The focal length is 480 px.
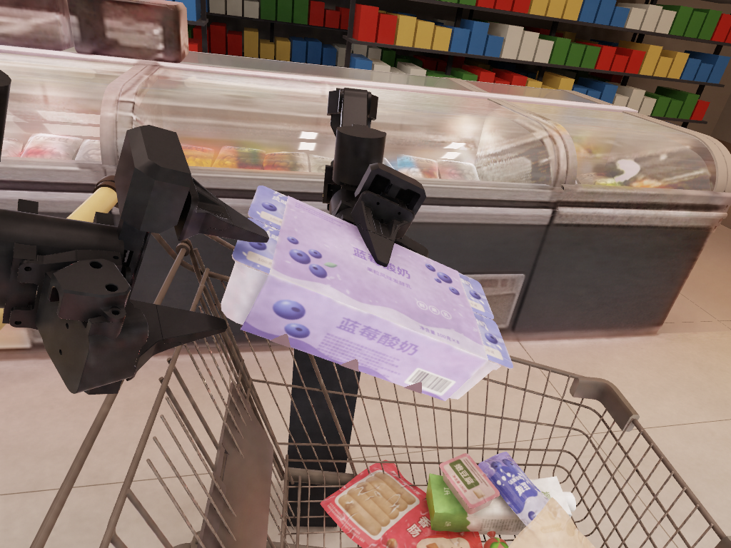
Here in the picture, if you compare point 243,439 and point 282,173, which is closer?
point 243,439

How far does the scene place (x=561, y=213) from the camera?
1.788 meters

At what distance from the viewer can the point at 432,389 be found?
1.363 ft

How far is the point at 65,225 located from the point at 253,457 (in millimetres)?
473

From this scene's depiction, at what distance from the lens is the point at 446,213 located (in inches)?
66.23

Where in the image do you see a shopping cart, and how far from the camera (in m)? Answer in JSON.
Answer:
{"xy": [245, 514], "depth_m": 0.586}

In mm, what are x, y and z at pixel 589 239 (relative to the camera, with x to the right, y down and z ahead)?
(873, -135, 1881)

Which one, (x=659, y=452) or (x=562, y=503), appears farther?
(x=562, y=503)

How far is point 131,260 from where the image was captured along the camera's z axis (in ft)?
1.016

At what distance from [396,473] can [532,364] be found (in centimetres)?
33.8

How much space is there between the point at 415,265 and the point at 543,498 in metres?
0.551

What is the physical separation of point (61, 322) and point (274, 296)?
0.441ft

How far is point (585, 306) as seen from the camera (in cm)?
206.5

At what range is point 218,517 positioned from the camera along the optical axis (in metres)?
0.525

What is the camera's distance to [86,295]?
23.2 cm

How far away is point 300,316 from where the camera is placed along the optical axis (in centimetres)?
36.2

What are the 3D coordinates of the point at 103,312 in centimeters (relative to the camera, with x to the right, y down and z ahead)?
(-13.0, 1.9, 23.9)

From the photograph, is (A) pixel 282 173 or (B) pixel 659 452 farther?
(A) pixel 282 173
